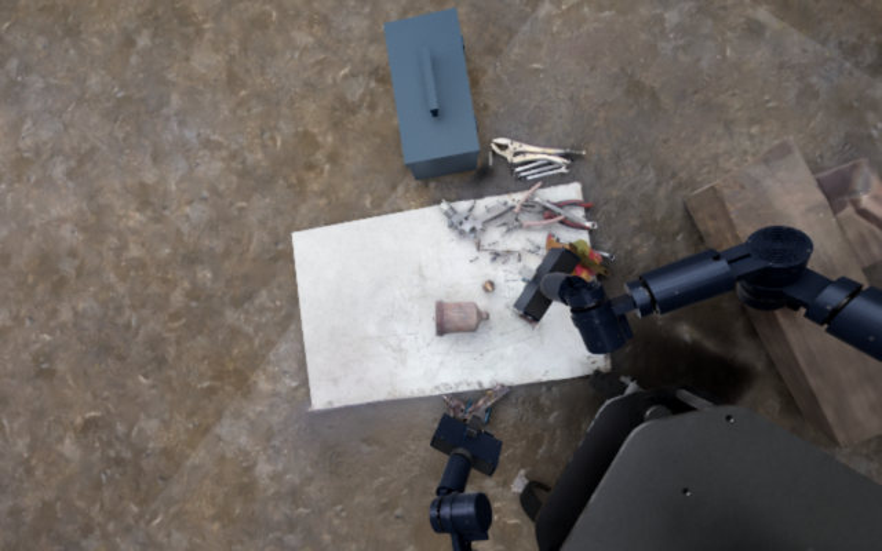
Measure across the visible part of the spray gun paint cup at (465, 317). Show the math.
True size ≈ 12.5 cm
Opposite edges: (444, 318), (489, 316)
Size in pixels = sqrt((489 - 444)^2 + (318 - 316)^2) = 45 px
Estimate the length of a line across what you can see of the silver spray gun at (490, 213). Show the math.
True size ≈ 19.4 cm
Opposite edges: (448, 226), (515, 207)
Size in pixels = sqrt((515 - 448)^2 + (226 - 207)^2) = 70 px
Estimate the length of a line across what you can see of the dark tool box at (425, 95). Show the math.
True size ≈ 18.6 cm
Opposite edges: (395, 100), (469, 88)
Size in pixels = sqrt((469 - 395)^2 + (100 - 88)^2) = 75 px
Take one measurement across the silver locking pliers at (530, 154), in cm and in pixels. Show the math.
True size ≈ 20.9 cm
Opposite edges: (492, 148), (567, 160)
Size in pixels = sqrt((567 - 492)^2 + (160 - 148)^2) = 76 px
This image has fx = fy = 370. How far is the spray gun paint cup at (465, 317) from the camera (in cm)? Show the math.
Distance = focal length * true size / size in pixels = 370 * 12.5 / 45 = 102.8 cm
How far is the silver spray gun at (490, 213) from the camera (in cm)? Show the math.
Distance = focal length * true size / size in pixels = 370 * 19.4 / 70 = 102.5 cm
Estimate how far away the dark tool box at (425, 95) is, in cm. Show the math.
Distance = focal length * true size / size in pixels = 370 * 18.6 / 75 = 91.8 cm
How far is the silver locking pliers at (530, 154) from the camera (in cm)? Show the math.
Distance = focal length * true size / size in pixels = 370 * 20.9 / 76 = 101.7 cm
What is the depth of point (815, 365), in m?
0.815
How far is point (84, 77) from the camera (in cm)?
117.8
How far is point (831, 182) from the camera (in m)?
0.852
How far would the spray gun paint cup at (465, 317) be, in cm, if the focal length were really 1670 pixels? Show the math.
Distance = focal length * true size / size in pixels = 1670 * 12.5 / 45 = 463.9 cm
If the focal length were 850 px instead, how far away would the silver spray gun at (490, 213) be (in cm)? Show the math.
Distance = focal length * true size / size in pixels = 850 * 19.4 / 70 = 235.6 cm
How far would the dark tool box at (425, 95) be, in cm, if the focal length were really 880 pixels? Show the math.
Distance = focal length * true size / size in pixels = 880 * 18.6 / 75 = 218.2 cm
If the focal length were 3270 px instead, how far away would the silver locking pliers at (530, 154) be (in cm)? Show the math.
Distance = focal length * true size / size in pixels = 3270 * 20.9 / 76 = 899.2 cm
